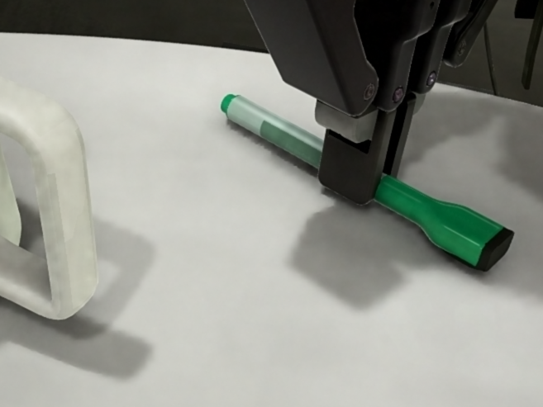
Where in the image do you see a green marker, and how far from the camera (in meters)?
(269, 124), 0.268 meters

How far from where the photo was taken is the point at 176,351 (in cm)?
18.7

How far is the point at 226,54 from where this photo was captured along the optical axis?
338 mm

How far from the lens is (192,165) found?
259 mm

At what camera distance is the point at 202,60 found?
33.0 centimetres

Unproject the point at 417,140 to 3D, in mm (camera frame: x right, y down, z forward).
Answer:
(61, -26, 295)

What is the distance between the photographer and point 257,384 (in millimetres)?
181

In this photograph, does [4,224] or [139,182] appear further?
[139,182]

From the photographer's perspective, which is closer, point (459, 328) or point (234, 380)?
point (234, 380)

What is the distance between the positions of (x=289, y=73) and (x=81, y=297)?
0.274ft

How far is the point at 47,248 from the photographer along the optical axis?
0.16 metres

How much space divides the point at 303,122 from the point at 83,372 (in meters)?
0.15

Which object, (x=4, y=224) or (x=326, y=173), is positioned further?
(x=326, y=173)

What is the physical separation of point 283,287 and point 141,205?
5.7 centimetres

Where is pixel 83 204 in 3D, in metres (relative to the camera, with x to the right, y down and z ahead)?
(-0.041, 0.000, 0.160)

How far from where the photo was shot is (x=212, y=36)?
2.17 metres

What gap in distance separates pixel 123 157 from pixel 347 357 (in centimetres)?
11.3

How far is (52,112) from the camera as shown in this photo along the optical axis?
14.9cm
